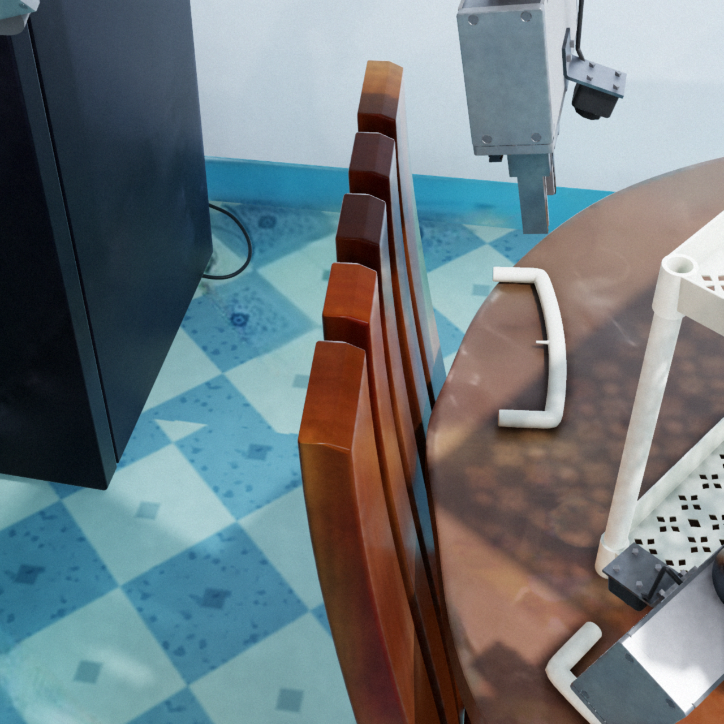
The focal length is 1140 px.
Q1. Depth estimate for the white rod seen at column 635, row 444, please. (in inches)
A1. 27.9

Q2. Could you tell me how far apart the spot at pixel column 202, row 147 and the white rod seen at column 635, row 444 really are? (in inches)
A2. 62.6

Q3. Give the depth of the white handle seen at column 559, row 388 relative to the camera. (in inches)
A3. 36.4

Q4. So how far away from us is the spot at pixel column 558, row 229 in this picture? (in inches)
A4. 43.0

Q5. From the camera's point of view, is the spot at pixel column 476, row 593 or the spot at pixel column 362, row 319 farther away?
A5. spot at pixel column 476, row 593

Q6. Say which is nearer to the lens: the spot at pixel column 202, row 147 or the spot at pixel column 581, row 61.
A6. spot at pixel column 581, row 61

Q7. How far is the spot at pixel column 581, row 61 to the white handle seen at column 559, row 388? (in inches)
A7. 12.9

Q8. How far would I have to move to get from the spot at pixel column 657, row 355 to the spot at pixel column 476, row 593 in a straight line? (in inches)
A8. 9.3

